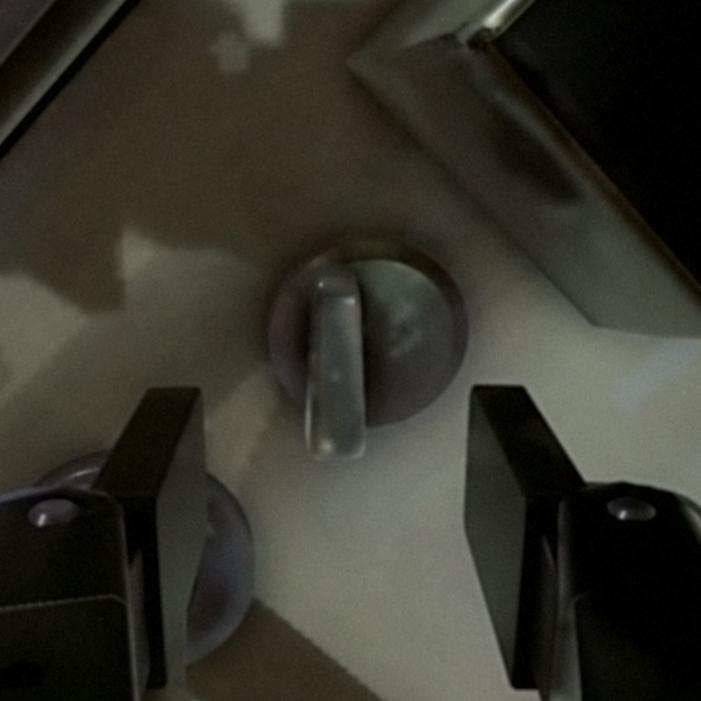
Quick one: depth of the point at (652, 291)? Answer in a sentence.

The camera is separated from the point at (652, 291) by 16 centimeters.

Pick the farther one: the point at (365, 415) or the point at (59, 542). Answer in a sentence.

Checking the point at (365, 415) against the point at (59, 542), the farther from the camera turns out to be the point at (365, 415).

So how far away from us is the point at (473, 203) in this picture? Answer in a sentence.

The camera sees the point at (473, 203) at a depth of 18 centimeters.

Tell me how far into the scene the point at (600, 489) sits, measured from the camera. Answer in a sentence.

The point at (600, 489) is at a depth of 9 centimeters.

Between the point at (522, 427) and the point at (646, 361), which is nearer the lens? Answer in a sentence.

Of the two, the point at (646, 361) and the point at (522, 427), the one nearest the camera is the point at (522, 427).

